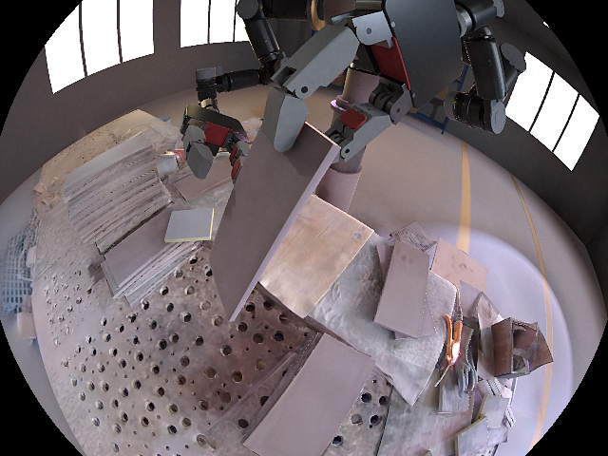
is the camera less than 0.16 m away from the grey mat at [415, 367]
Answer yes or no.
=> No.
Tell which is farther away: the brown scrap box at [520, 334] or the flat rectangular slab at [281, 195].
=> brown scrap box
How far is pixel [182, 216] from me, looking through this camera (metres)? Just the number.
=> 0.507
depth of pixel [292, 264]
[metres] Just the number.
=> 0.537
